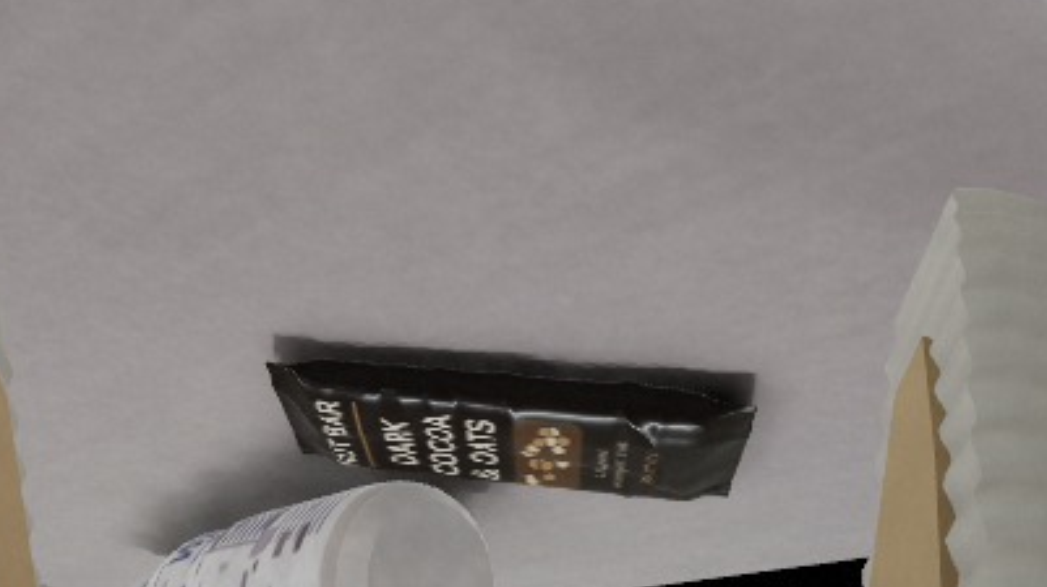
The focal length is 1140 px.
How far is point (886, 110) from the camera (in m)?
0.21
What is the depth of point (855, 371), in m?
0.29
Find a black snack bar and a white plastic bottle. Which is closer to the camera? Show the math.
Black snack bar: at (567, 421), depth ≈ 30.5 cm
White plastic bottle: at (387, 562), depth ≈ 34.9 cm
Compare the depths: 30.5 < 34.9
Answer: black snack bar
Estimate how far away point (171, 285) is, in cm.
30.5
